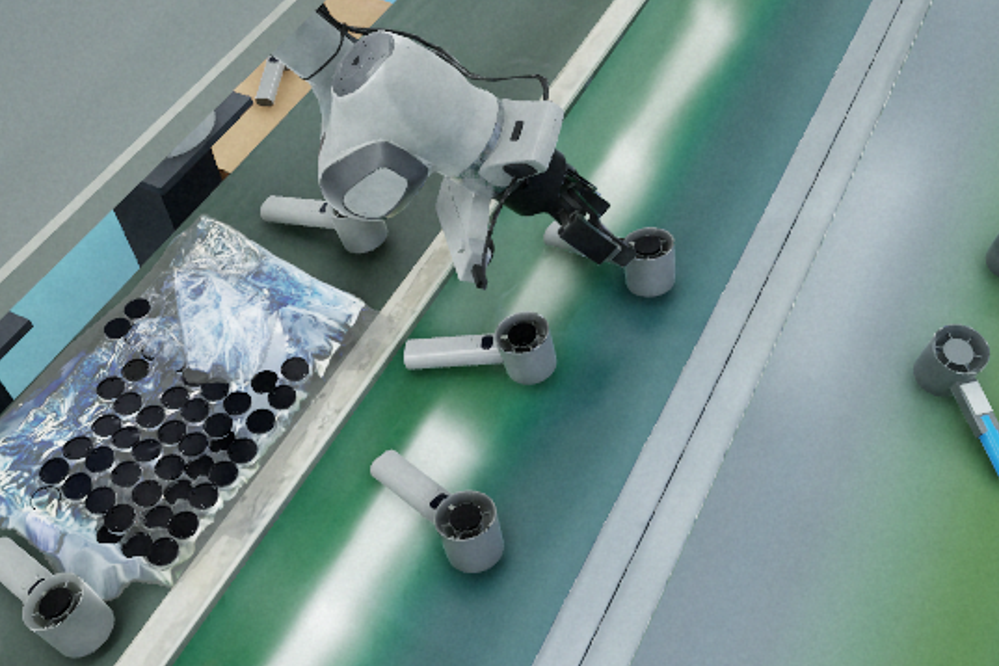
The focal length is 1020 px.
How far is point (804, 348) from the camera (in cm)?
109.6
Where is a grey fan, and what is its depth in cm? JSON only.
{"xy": [653, 266], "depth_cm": 110.3}
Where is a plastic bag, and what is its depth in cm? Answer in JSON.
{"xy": [199, 304], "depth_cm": 105.9}
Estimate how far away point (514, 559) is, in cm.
96.2
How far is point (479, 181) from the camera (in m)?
0.965
